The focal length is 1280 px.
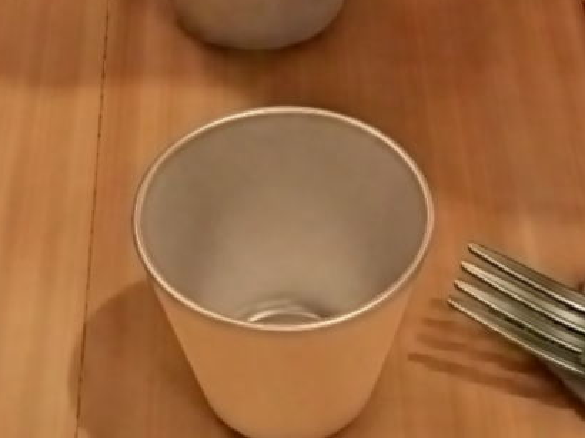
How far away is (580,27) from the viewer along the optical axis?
1.388ft

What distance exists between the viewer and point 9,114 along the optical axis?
0.399 metres

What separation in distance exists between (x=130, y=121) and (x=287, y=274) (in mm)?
89

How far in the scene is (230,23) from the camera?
0.404 meters

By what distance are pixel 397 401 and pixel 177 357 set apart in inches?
2.32

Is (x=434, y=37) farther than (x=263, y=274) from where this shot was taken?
Yes

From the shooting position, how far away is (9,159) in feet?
1.267

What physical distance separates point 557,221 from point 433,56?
78mm

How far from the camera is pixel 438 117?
1.298 ft

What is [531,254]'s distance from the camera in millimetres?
358

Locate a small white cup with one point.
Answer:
(261, 201)

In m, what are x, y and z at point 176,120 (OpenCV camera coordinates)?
(-0.036, -0.030, 0.396)

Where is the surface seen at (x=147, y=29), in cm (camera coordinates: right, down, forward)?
(-4.7, -6.2, 42.5)

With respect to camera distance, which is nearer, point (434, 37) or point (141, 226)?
point (141, 226)

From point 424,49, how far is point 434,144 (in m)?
0.044

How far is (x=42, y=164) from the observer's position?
0.384 metres

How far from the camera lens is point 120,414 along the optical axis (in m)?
0.325

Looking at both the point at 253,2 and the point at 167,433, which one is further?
the point at 253,2
